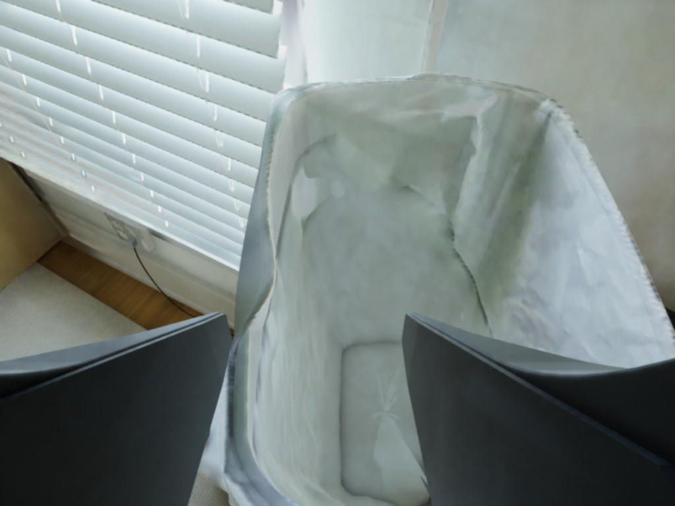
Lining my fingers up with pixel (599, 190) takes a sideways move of 14.7 cm right.
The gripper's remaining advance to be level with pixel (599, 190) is 12.9 cm.
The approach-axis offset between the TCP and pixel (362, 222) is 24.7 cm.
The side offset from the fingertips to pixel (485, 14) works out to 14.2 cm right.
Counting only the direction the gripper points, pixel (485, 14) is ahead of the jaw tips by 38.1 cm.
